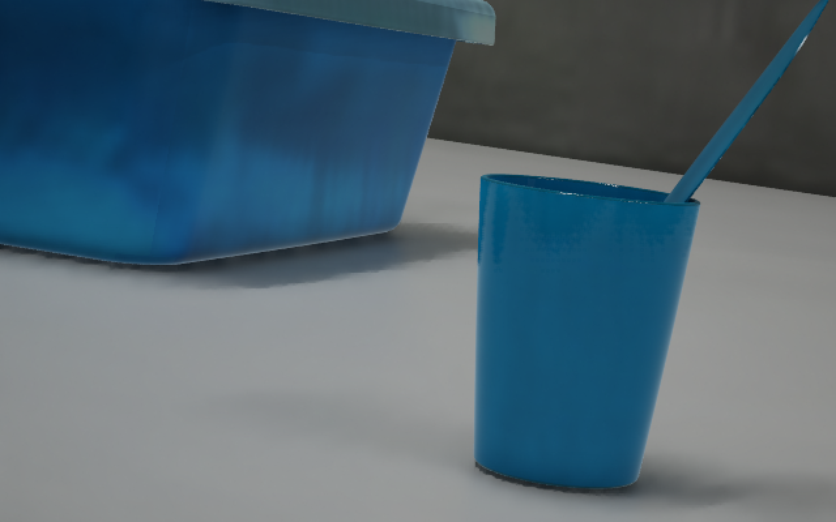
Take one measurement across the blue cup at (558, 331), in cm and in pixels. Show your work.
Real span ≈ 3.6 cm
Edge pixels: (475, 322), (670, 344)
Apparent span = √((670 - 475)² + (344 - 322)²) = 196 px
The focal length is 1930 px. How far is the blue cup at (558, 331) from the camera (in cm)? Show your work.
Depth = focal length · real span / apparent span = 1930 · 3.6 / 196 = 35.4 cm
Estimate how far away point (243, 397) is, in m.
0.402
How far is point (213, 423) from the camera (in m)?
0.372
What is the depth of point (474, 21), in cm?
74.6
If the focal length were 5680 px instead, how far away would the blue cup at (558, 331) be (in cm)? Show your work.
Depth = focal length · real span / apparent span = 5680 · 3.6 / 196 = 104.3 cm
